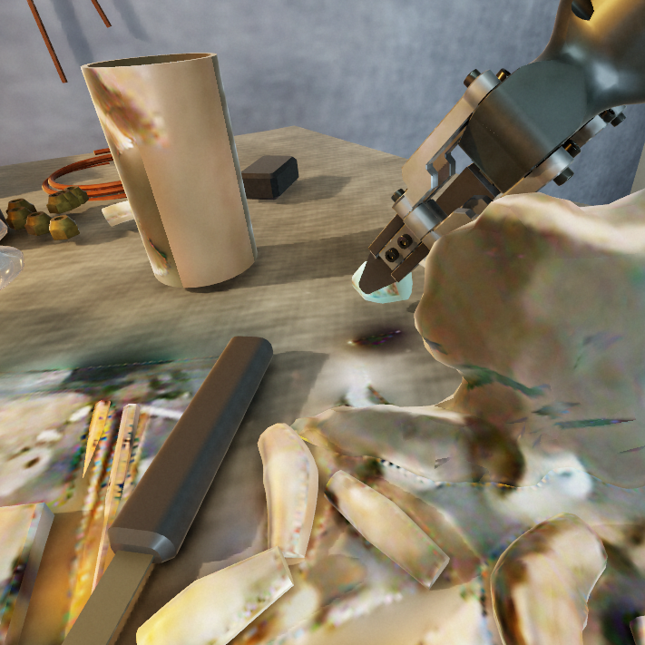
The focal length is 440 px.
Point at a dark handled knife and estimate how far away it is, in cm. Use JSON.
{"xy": [223, 395], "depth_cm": 17.8}
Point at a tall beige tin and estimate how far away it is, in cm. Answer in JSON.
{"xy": [162, 155], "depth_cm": 24.1}
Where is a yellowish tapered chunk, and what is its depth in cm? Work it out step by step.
Position in the image: (178, 628)
Edges: (190, 584), (233, 637)
Size in pixels = √((233 − 190)² + (637 − 584)²) = 68 px
True size ≈ 1.8 cm
Depth = focal length × true size ÷ size in pixels = 440 × 1.8 ÷ 68 = 11.6 cm
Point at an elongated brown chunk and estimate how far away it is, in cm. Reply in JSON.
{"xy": [543, 592], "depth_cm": 11.0}
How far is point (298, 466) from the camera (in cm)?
14.9
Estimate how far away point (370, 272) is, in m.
0.208
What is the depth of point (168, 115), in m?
0.232
